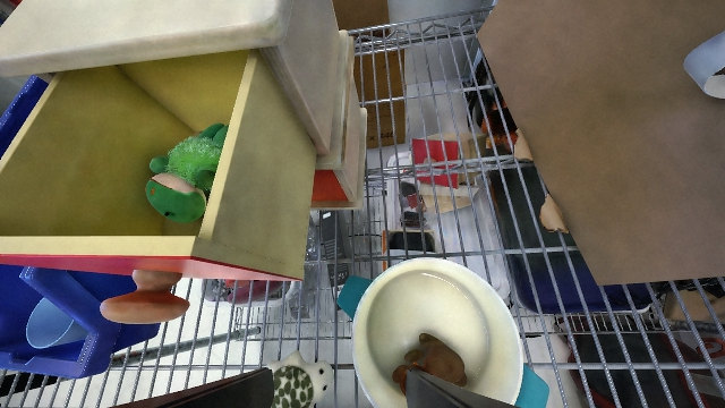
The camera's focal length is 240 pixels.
the green toy at pixel (196, 168) lateral side relative to the gripper - left
fingertip-to-spot at (309, 396) lateral offset - left 3.9 cm
Aim at the wooden drawer box at pixel (349, 188) image vertical direction - up
the spot at (111, 59) left-right relation to gripper - left
claw tip to the spot at (577, 40) distance - 34.6 cm
forward gripper travel left to the green toy at pixel (196, 168) - 9.7 cm
